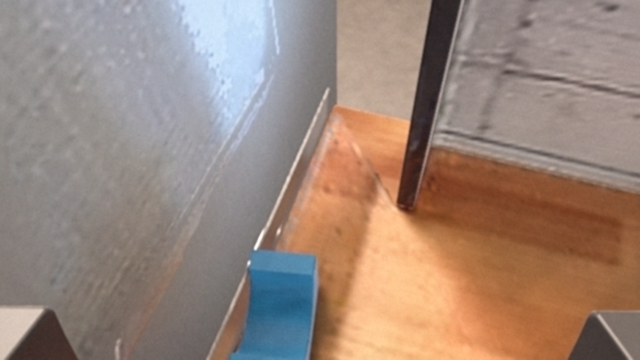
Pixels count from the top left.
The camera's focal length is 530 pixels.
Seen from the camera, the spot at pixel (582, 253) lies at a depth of 10.7 inches.
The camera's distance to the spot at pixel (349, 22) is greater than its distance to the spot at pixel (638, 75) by 49.2 inches.
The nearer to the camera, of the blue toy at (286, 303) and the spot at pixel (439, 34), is the spot at pixel (439, 34).
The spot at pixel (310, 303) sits 9.6 inches from the camera.
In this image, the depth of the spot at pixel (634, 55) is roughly 8.8 inches.
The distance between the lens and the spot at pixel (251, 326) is 9.6 inches.
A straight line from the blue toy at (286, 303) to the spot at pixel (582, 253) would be 6.1 inches long.
